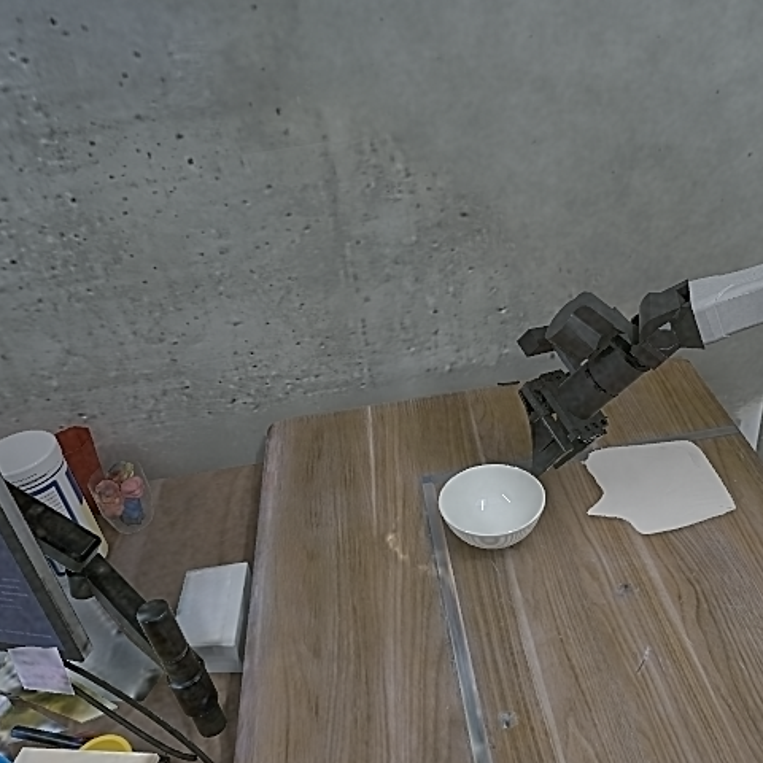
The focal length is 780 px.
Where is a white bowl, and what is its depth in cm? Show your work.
Location: (488, 520)
Endpoints: (438, 506), (543, 506)
Apparent size = 543 - 438 = 105 px
Real size: about 13.8 cm
Depth = focal length * real size / apparent size = 780 * 13.8 / 105 = 102.5 cm
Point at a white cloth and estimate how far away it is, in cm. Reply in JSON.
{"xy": [670, 477], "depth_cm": 111.5}
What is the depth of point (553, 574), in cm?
100.0
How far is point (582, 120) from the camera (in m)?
1.120
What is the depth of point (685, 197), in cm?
120.3
